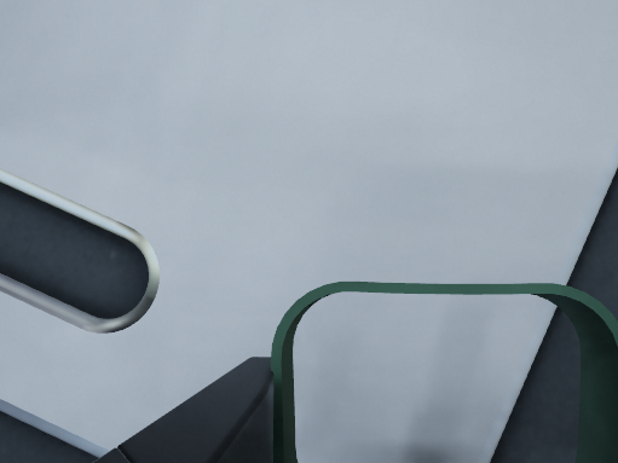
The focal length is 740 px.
(1) From where this photo was taken, how far away is the dark green ring @ (601, 461)? Roughly is fine.
Solution: 0.10 meters.
(2) What depth would a depth sensor at the camera report for the spot at pixel (99, 172)? Roughly is fine.
Solution: 0.18 meters.
(3) Estimate depth: the spot at pixel (415, 179). Roughly is fine.
Solution: 0.18 meters.
(4) What's the distance to the spot at pixel (556, 226) from the camera position? Roughly is fine.
Solution: 0.17 meters.
(5) Let me know the depth of the spot at pixel (59, 275). Roughly is fine.
Solution: 0.19 meters.
(6) From where this photo was taken, how far away is the spot at pixel (487, 154)? Roughly is fine.
Solution: 0.17 meters.
(7) Does the spot at pixel (525, 264) lie beyond 0.33 meters of the camera? True or false?
Solution: False.
(8) Is the separation between the spot at pixel (57, 400) and the camera under 0.3 meters? True or false?
Solution: True.
